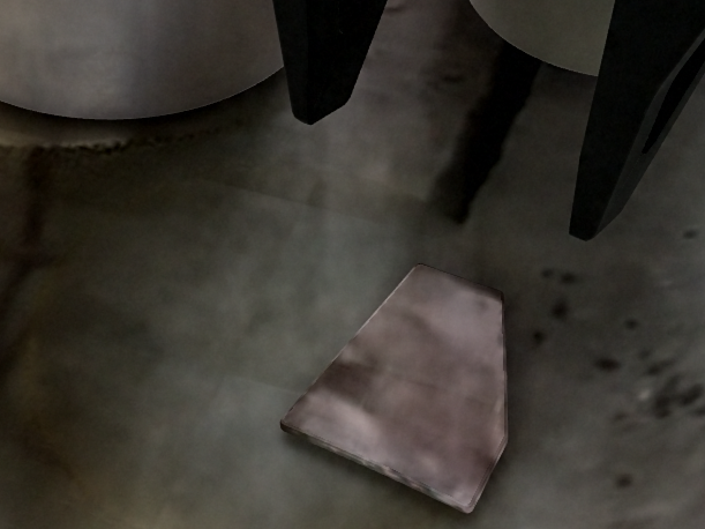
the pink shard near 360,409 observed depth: 34.2 cm
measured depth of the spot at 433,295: 36.1 cm
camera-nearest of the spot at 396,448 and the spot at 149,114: The spot at 396,448
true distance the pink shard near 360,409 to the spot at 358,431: 0.5 cm
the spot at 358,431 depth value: 33.9 cm
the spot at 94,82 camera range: 38.4 cm
